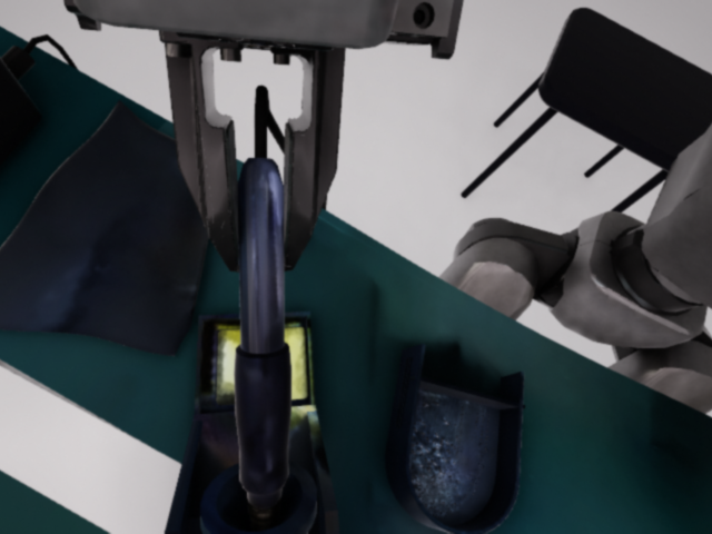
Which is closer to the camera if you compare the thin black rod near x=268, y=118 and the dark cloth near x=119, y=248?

The thin black rod is closest.

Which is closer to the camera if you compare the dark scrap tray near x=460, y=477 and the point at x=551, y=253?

The dark scrap tray near x=460, y=477 is closest.

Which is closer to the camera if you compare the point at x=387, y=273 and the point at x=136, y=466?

The point at x=136, y=466 is closest.

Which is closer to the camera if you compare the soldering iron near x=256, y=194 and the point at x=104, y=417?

The soldering iron near x=256, y=194 is closest.

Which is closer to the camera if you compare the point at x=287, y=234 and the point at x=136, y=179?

The point at x=287, y=234 is closest.

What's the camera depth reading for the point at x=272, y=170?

About 0.132m.

